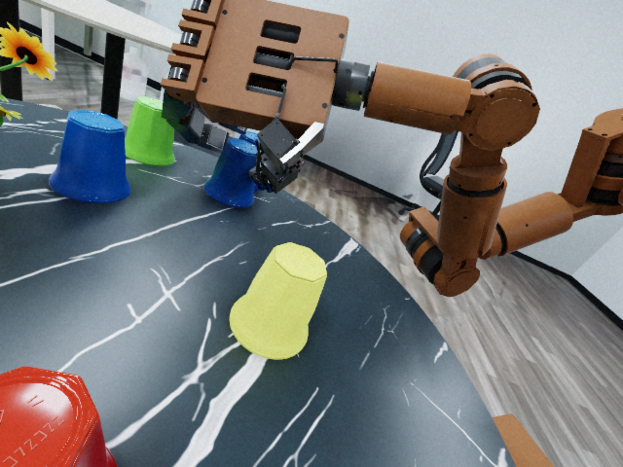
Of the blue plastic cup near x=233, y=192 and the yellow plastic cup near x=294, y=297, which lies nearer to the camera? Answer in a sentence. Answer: Pretty sure it's the yellow plastic cup.
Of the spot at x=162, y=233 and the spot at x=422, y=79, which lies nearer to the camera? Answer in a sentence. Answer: Pretty sure it's the spot at x=422, y=79.
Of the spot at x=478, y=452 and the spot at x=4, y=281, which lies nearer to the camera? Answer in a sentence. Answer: Pretty sure it's the spot at x=4, y=281.
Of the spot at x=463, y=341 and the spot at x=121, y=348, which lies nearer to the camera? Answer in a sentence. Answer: Pretty sure it's the spot at x=121, y=348.
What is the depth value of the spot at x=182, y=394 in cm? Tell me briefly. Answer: Maybe 20.1cm.
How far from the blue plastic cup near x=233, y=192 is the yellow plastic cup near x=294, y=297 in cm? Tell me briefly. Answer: Looks like 23.6cm.
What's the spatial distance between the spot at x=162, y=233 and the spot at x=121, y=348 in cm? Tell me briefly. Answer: Roughly 14.3cm.
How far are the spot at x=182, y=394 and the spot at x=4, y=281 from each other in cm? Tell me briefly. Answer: About 15.1cm apart.
